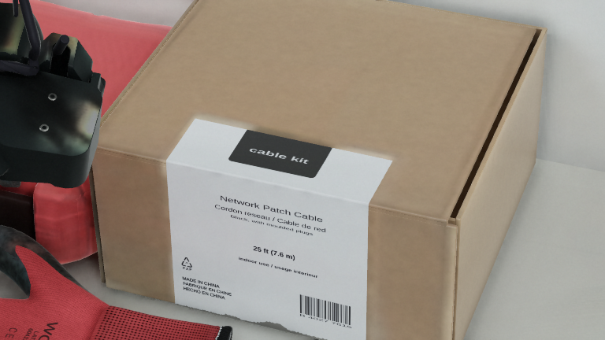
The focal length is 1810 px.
Range to the point at (329, 124)? Use a full sentence.
Answer: Relative to the camera, the point at (329, 124) sits at a depth of 111.6 centimetres.
how far away is the point at (592, 248) from the point at (426, 332)
Use a full sentence.
Answer: The actual distance between the point at (426, 332) and the point at (592, 248) is close to 16.5 centimetres.
I'm wondering how far the point at (329, 124) is from the point at (166, 318). Use a full sentence.
Answer: In the real scene, the point at (166, 318) and the point at (329, 124) are separated by 15.5 centimetres, point to point.
Give the depth of the point at (592, 248) relative to the camera. Use a full sentence.
Answer: The point at (592, 248) appears at a camera distance of 119.8 centimetres.
What's the range from the camera to the point at (577, 134)? Use a full sentence.
Answer: The distance between the lens and the point at (577, 134) is 125.7 centimetres.
Determine whether the point at (349, 138) is located at a distance greater than 200 centimetres from the camera. (Y/N)
Answer: N.
So how far is the point at (577, 134) from the point at (349, 138)? Use a full sentence.
Answer: The distance from the point at (577, 134) to the point at (349, 138) is 22.2 centimetres.
